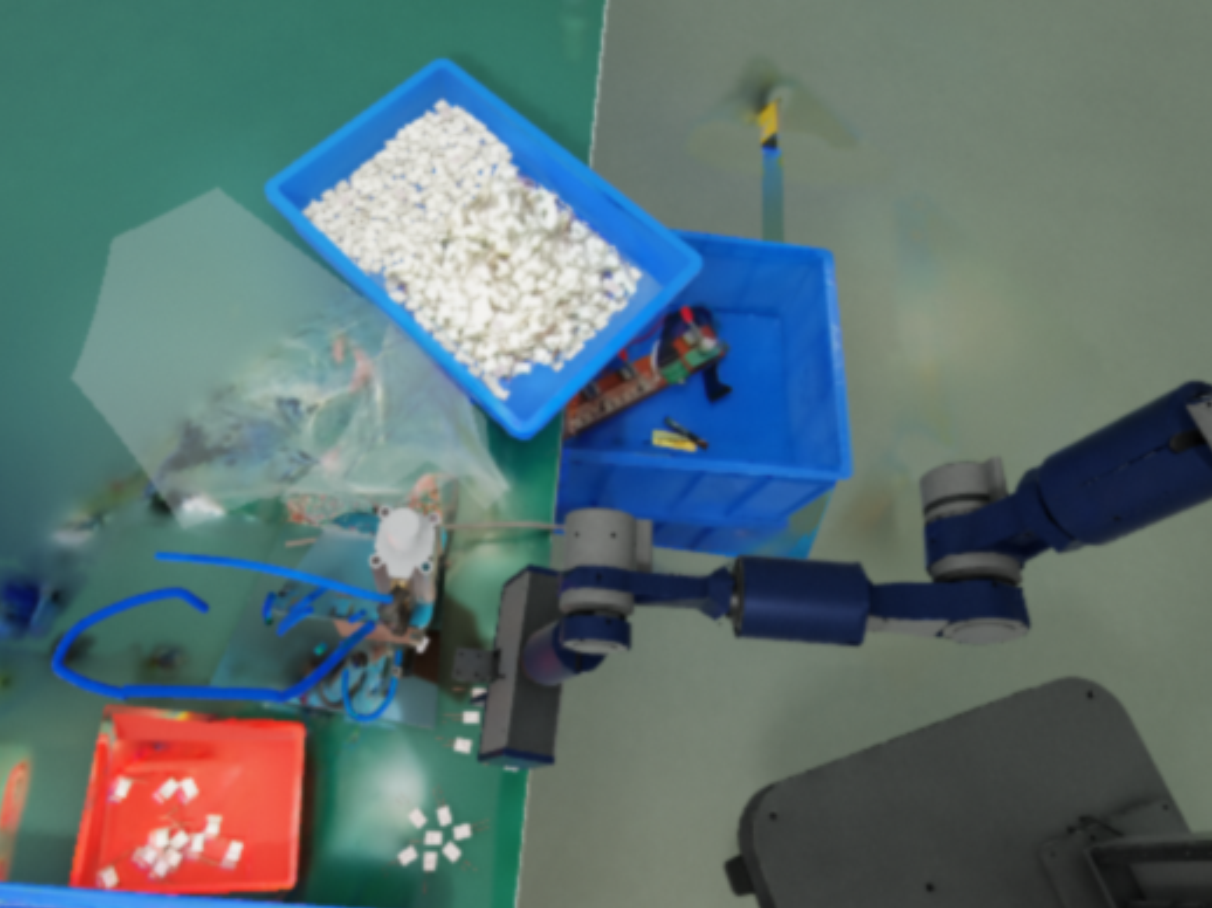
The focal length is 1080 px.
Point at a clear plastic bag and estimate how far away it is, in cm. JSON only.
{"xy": [228, 377], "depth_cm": 110.7}
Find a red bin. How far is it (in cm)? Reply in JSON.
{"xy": [235, 787], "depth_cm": 100.8}
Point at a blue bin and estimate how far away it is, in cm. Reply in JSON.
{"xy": [644, 246], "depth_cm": 127.7}
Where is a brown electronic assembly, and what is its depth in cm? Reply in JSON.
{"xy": [689, 345], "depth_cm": 180.1}
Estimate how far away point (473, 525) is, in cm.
112.3
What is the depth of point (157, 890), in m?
0.916
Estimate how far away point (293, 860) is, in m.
0.934
